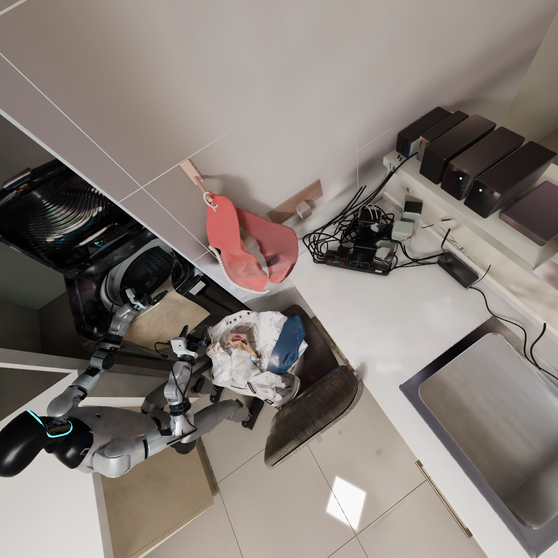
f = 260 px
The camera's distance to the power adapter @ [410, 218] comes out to 972 mm.
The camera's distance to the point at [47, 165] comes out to 1094 mm.
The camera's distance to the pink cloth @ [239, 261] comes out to 865 mm.
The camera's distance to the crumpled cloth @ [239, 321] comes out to 1171 mm.
